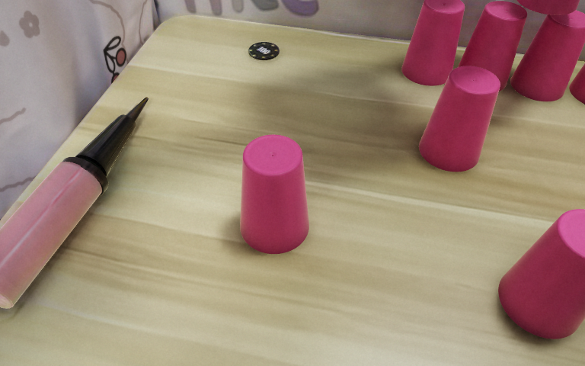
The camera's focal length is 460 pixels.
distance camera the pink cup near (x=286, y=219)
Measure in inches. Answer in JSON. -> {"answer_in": 13.6}
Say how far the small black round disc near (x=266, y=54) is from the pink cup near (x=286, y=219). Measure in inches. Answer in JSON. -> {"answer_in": 11.4}
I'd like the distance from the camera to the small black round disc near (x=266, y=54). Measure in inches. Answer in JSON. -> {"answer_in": 22.3}
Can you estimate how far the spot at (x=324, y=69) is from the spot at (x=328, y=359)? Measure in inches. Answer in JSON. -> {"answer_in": 13.8}
